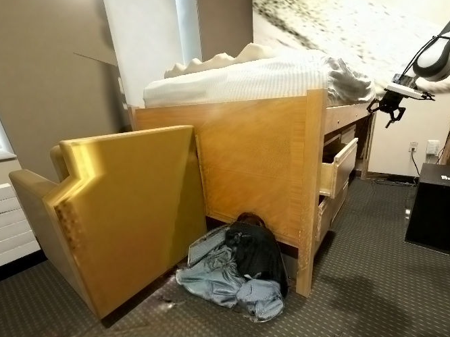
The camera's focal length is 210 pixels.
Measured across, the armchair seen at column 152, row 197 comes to 100.7 centimeters.
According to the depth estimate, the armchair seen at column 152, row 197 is 103.9 centimeters from the camera.
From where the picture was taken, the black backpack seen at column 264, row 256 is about 110.8 centimeters away.
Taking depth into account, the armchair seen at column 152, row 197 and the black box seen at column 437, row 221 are 174.0 centimeters apart.
